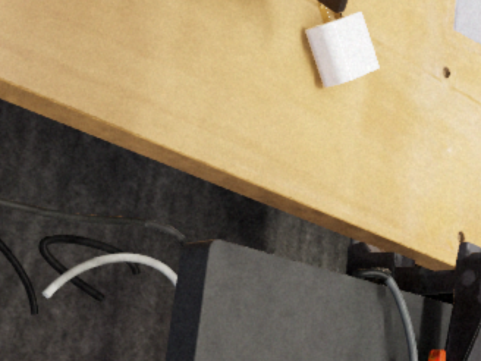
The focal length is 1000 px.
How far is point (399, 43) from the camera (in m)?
0.77
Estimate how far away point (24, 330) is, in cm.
130.0
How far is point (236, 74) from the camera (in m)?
0.64
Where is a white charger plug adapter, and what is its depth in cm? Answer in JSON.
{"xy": [330, 52], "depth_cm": 68.0}
